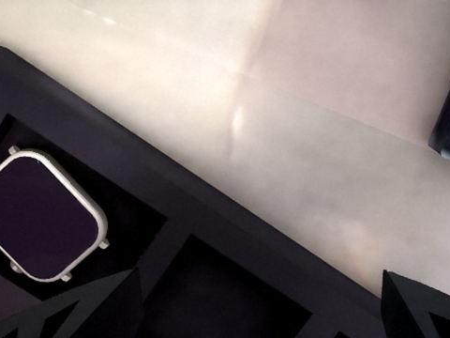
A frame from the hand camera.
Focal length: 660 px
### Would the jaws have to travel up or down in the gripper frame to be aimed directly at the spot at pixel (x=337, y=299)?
Down.

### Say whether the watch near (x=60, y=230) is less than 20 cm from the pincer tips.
Yes.

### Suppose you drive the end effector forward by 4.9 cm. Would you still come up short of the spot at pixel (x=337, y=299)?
Yes.

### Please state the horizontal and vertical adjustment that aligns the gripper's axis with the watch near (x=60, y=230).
7.8 cm left / 3.5 cm down.

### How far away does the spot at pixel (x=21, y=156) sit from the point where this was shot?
23.5 cm.

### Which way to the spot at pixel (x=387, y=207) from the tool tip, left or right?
Right.

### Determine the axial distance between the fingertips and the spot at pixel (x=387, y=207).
12.4 cm.

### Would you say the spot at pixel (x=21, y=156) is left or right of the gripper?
Left.

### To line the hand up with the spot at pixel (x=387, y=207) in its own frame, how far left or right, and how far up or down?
4.4 cm right / 4.0 cm down.

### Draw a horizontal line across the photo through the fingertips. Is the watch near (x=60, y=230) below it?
No.

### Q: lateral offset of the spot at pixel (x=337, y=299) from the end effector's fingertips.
2.3 cm right.

